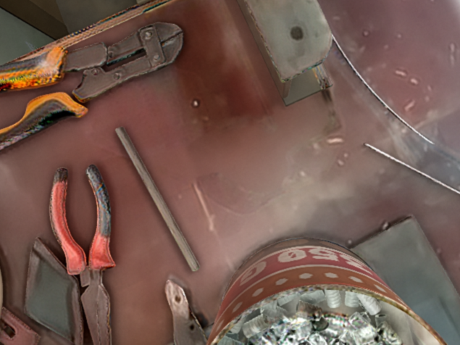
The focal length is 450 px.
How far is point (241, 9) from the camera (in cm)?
39.5
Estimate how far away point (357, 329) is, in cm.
29.7
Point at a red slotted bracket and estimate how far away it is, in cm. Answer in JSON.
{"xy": [10, 321], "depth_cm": 38.5}
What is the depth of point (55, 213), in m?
0.380
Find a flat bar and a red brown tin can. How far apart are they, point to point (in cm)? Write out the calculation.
Flat bar: at (161, 205), depth ~ 38.6 cm
Red brown tin can: at (276, 264), depth ~ 30.0 cm
Gap across the image ~ 9.9 cm
Depth gap = 38.6 - 30.0 = 8.6 cm
Total distance = sqrt(gap across the image**2 + depth gap**2) = sqrt(9.9**2 + 8.6**2) = 13.1 cm
